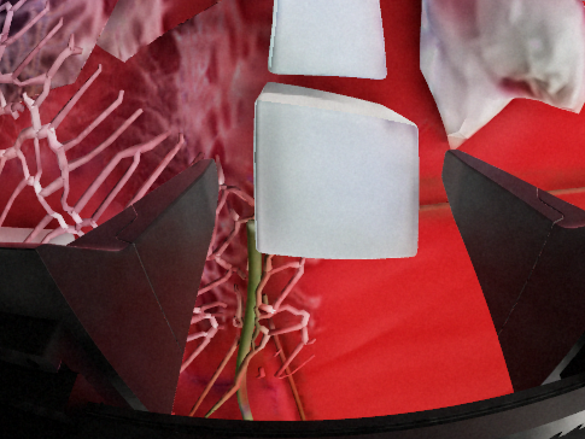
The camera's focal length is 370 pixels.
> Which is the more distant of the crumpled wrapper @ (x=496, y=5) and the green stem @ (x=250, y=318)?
The green stem.
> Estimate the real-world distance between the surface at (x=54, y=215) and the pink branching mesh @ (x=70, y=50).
~56 millimeters.
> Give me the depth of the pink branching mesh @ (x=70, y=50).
~97 millimeters.
